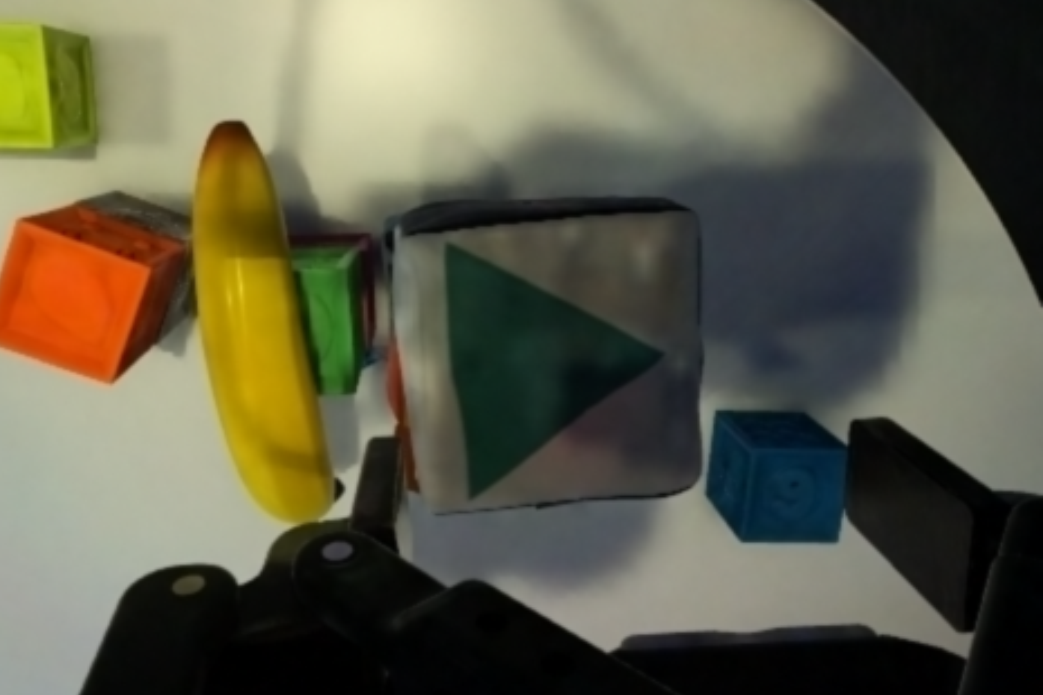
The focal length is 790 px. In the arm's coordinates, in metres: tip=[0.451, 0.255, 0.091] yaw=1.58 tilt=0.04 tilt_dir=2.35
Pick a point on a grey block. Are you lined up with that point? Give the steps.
Grey block: at (133, 209)
Where the gripper would land: (579, 384)
Gap right in the picture ≈ -0.184 m
Gap up in the picture ≈ 0.027 m
Picture right, in the arm's axes = (cos(yaw), sin(yaw)) = (cos(1.58), sin(1.58)) = (-0.009, 1.000)
Picture up, in the arm's axes = (-sin(yaw), cos(yaw)) = (-1.000, -0.009)
Move = gap right × picture right + gap up × picture up = -0.184 × (-0.009, 1.000) + 0.027 × (-1.000, -0.009) = (-0.025, -0.184) m
Target = tip + move = (0.451, 0.255) + (-0.025, -0.184) = (0.426, 0.071) m
Distance to move = √((-0.025)² + (-0.184)²) = 0.186 m
Lined up (within 0.02 m)? 0.186 ≥ 0.02, so no
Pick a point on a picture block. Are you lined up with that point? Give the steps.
Picture block: at (593, 330)
Where the gripper would land: (579, 384)
Gap right in the picture ≈ 0.004 m
Gap up in the picture ≈ 0.013 m
Picture right, in the arm's axes = (cos(yaw), sin(yaw)) = (cos(1.58), sin(1.58)) = (-0.009, 1.000)
Picture up, in the arm's axes = (-sin(yaw), cos(yaw)) = (-1.000, -0.009)
Move = gap right × picture right + gap up × picture up = 0.004 × (-0.009, 1.000) + 0.013 × (-1.000, -0.009) = (-0.013, 0.004) m
Target = tip + move = (0.451, 0.255) + (-0.013, 0.004) = (0.438, 0.259) m
Distance to move = √((-0.013)² + 0.004²) = 0.014 m
Lined up (within 0.02 m)? 0.014 < 0.02, so yes
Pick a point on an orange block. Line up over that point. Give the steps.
Orange block: at (86, 303)
Where the gripper would land: (579, 384)
Gap right in the picture ≈ -0.175 m
Gap up in the picture ≈ -0.001 m
Picture right, in the arm's axes = (cos(yaw), sin(yaw)) = (cos(1.58), sin(1.58)) = (-0.009, 1.000)
Picture up, in the arm's axes = (-sin(yaw), cos(yaw)) = (-1.000, -0.009)
Move = gap right × picture right + gap up × picture up = -0.175 × (-0.009, 1.000) + (-0.001) × (-1.000, -0.009) = (0.003, -0.175) m
Target = tip + move = (0.451, 0.255) + (0.003, -0.175) = (0.454, 0.080) m
Distance to move = √(0.003² + (-0.175)²) = 0.175 m
Lined up to begin with (within 0.02 m)? 0.175 ≥ 0.02, so no
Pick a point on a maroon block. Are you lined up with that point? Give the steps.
Maroon block: at (368, 265)
Where the gripper would land: (579, 384)
Gap right in the picture ≈ -0.067 m
Gap up in the picture ≈ -0.009 m (as if seen from straight overhead; perspective puts the point's pixel above the landing spot)
Picture right, in the arm's axes = (cos(yaw), sin(yaw)) = (cos(1.58), sin(1.58)) = (-0.009, 1.000)
Picture up, in the arm's axes = (-sin(yaw), cos(yaw)) = (-1.000, -0.009)
Move = gap right × picture right + gap up × picture up = -0.067 × (-0.009, 1.000) + (-0.009) × (-1.000, -0.009) = (0.010, -0.067) m
Target = tip + move = (0.451, 0.255) + (0.010, -0.067) = (0.461, 0.188) m
Distance to move = √(0.010² + (-0.067)²) = 0.068 m
Lined up (within 0.02 m)? 0.068 ≥ 0.02, so no
